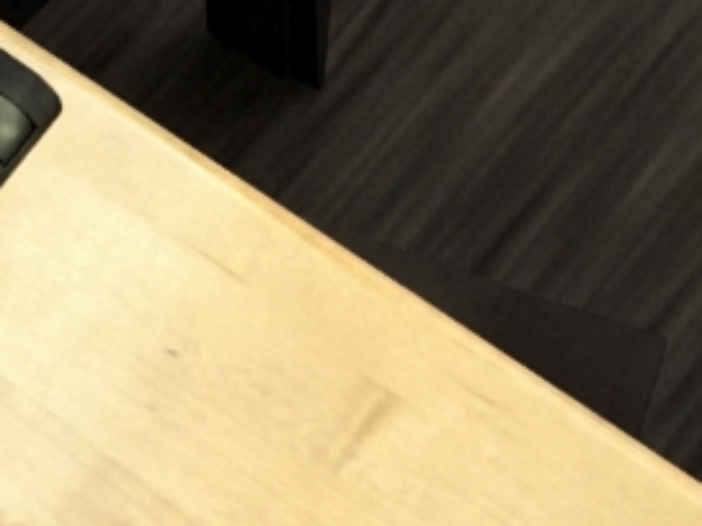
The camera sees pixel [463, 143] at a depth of 1.9 m.
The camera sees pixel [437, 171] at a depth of 1.8 m.
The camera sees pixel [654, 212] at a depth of 1.8 m.
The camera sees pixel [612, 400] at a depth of 1.7 m.
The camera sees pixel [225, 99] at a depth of 1.9 m.
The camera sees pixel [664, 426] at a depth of 1.8 m.
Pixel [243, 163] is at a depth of 1.8 m.
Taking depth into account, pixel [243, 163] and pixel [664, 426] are 0.3 m apart.
